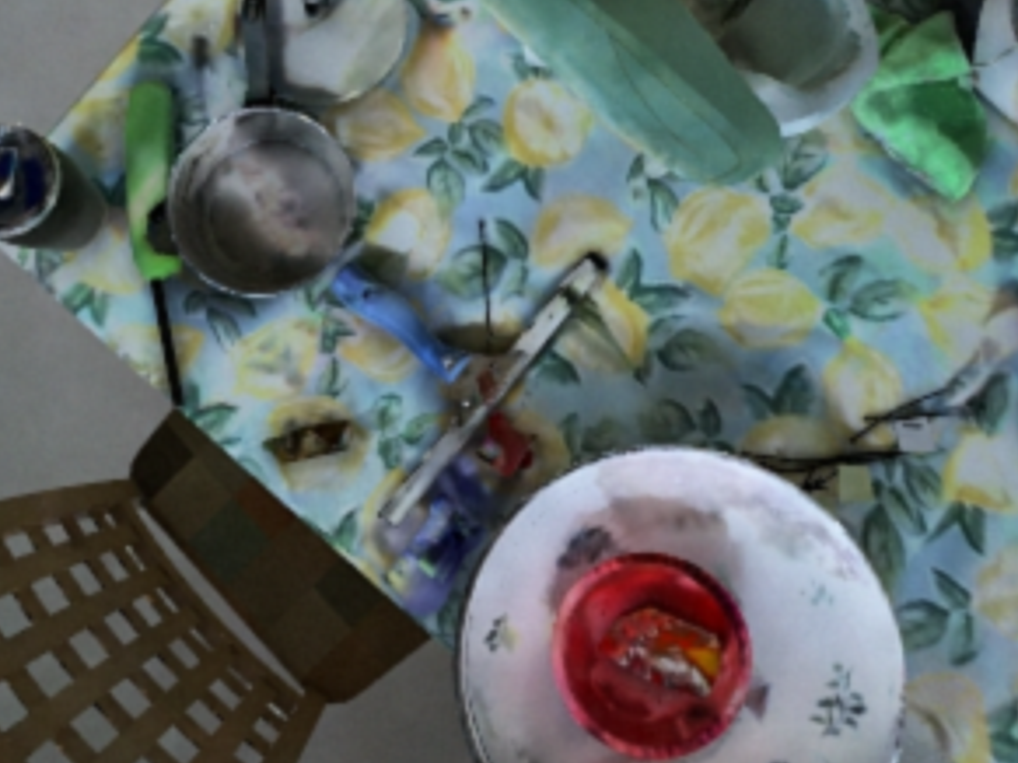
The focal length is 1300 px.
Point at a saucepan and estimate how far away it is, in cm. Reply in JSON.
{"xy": [271, 183], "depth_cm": 113.8}
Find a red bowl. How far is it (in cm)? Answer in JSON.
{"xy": [589, 673], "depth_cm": 101.1}
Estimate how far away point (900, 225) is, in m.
1.078
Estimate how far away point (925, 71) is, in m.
1.051
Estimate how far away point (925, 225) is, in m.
1.076
